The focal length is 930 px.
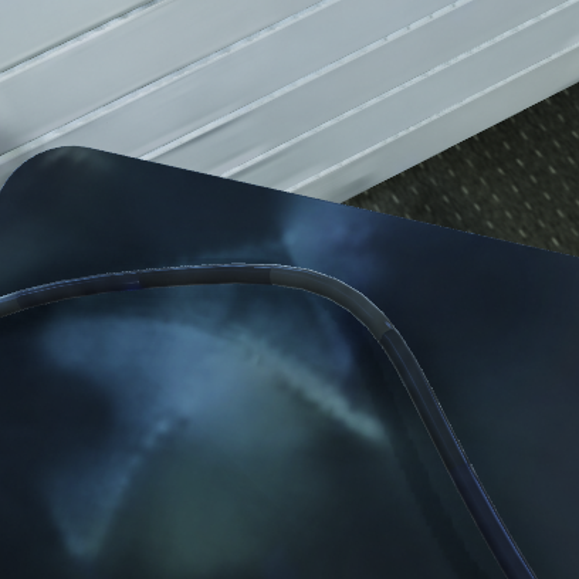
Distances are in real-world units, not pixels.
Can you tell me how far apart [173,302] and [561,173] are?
0.921 m

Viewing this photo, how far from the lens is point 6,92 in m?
0.576

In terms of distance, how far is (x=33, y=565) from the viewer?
0.242 m

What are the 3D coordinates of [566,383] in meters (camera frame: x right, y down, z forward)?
(0.072, 0.025, 0.251)

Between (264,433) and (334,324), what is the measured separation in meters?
0.037

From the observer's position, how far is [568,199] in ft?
3.597

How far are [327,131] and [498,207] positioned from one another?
371mm

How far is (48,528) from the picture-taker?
9.68 inches

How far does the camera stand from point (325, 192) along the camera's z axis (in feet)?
2.896

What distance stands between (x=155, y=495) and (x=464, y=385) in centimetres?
8.7

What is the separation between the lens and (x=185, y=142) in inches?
27.96

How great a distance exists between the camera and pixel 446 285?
0.265 m

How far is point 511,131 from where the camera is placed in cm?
113.8

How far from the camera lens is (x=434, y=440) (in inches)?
8.45

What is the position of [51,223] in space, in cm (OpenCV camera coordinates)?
(-7.4, -2.1, 28.4)

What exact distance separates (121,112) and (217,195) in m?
0.386

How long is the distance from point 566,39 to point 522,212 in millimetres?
268

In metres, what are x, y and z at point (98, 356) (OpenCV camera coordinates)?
(-0.055, 0.019, 0.265)
